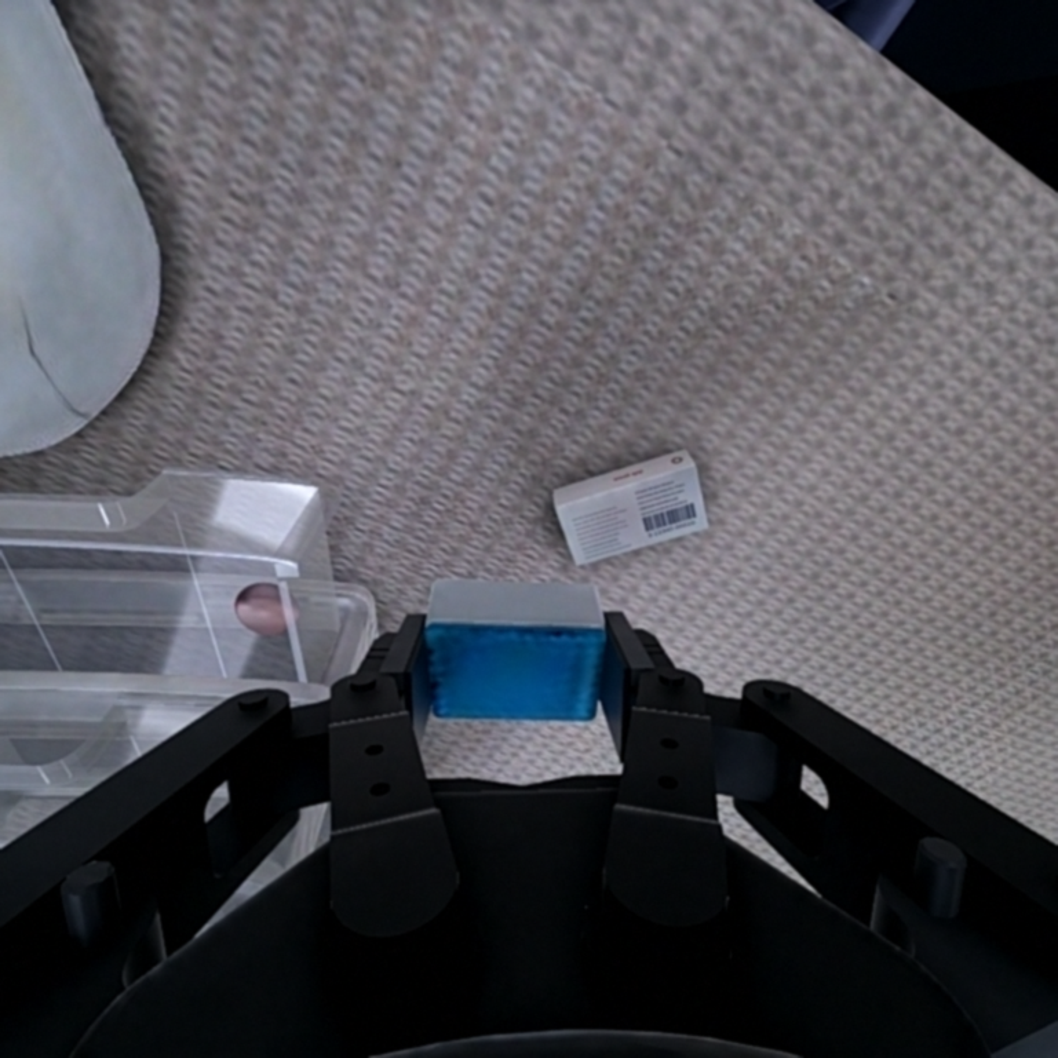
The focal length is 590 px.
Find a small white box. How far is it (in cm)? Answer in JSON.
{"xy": [660, 485], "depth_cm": 22.4}
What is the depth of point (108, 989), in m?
0.062
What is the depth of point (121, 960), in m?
0.065
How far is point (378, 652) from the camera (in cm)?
13.8
